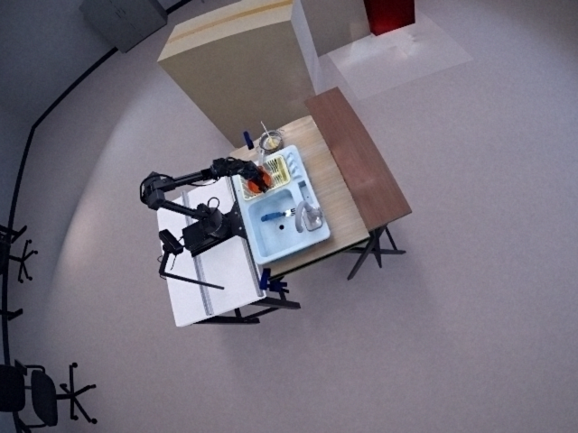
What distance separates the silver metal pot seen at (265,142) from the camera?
123.3 cm
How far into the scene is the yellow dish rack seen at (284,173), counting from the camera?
108.7 cm
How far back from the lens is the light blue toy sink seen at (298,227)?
83.3 cm
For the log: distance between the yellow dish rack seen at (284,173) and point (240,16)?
92.0 cm
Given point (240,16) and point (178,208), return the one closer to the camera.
point (178,208)
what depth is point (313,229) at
94.2 cm
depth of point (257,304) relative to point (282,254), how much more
23.3 cm
